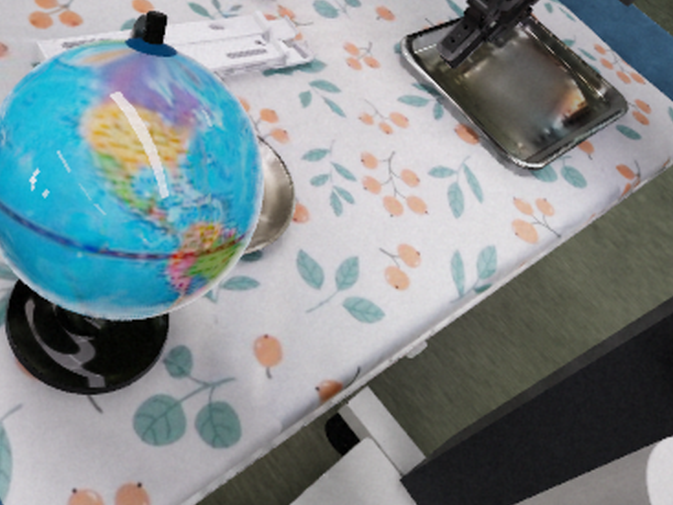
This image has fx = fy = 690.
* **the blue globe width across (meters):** 0.128
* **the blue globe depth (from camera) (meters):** 0.292
